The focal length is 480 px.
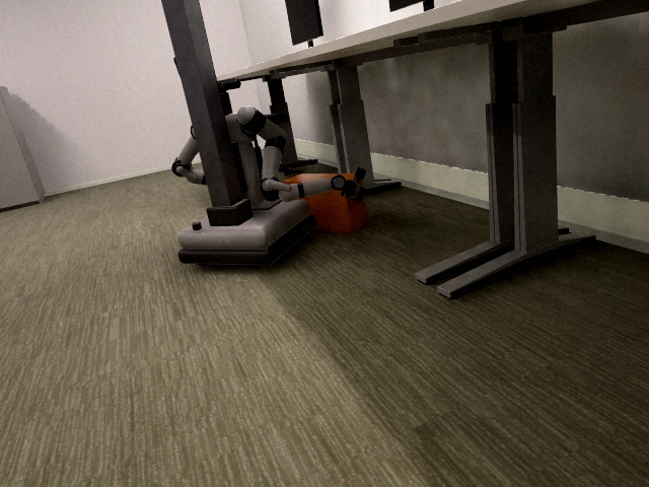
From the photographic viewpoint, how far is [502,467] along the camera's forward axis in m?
0.909

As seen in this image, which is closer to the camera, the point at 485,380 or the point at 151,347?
the point at 485,380

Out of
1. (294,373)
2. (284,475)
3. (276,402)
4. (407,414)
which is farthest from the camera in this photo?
(294,373)

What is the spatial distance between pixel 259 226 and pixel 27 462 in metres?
1.126

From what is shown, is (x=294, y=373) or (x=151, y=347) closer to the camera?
(x=294, y=373)

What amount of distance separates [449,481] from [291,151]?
11.457 ft

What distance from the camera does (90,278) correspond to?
7.641ft

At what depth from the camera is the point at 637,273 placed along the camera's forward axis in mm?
1515

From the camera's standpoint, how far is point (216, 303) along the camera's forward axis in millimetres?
1815

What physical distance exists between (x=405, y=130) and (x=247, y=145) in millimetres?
1137

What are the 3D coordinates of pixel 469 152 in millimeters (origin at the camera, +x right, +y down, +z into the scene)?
(713, -448, 2383)

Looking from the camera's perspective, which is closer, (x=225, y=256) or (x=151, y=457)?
(x=151, y=457)

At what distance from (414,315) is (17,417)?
1.161m

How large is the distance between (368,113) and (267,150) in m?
1.364

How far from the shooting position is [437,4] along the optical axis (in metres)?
2.299

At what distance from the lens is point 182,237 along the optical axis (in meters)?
2.130

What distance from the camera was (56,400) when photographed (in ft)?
4.507

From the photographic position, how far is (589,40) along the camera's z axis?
5.365 feet

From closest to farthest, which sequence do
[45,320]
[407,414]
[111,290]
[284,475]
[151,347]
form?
1. [284,475]
2. [407,414]
3. [151,347]
4. [45,320]
5. [111,290]

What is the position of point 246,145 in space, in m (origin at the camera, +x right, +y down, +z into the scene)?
(-0.339, -0.428, 2.111)

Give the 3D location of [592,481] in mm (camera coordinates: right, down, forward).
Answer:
(472, 418, 850)

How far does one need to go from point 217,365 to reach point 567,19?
136.7cm

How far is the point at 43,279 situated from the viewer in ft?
7.988
